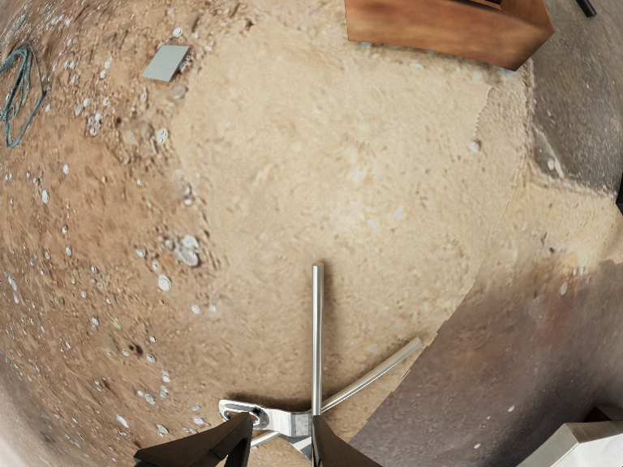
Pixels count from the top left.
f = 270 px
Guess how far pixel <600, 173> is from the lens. 14 centimetres.
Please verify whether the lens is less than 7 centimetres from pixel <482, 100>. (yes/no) No.
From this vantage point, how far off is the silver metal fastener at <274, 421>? 18 centimetres.
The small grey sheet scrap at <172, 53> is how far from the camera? 16 centimetres.
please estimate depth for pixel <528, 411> 18 centimetres.
